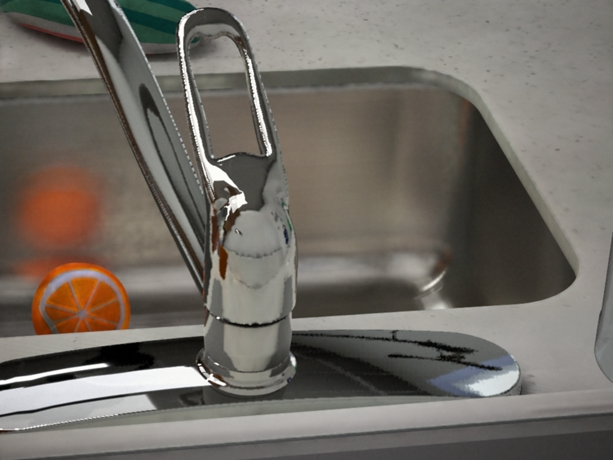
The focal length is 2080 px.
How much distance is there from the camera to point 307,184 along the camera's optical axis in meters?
1.273

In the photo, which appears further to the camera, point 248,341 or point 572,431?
point 248,341

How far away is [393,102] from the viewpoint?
49.49 inches

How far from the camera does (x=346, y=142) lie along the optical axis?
4.148ft

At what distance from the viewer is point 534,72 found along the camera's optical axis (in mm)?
1245

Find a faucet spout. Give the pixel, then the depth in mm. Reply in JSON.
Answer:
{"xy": [167, 170], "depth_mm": 940}

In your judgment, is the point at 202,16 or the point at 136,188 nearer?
the point at 202,16

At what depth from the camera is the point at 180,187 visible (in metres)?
0.938

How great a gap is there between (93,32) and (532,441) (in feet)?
1.051

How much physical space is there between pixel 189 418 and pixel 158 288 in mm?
381

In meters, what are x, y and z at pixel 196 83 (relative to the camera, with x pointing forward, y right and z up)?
(1.222, -0.065, 0.086)

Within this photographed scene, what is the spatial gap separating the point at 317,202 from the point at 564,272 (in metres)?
0.224

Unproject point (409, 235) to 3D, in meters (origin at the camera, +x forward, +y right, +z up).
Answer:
(1.304, 0.064, -0.004)

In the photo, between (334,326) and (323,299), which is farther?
(323,299)

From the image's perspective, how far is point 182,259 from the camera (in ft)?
4.200

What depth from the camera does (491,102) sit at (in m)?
1.207

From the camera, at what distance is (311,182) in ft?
4.178

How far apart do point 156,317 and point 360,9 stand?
0.234 meters
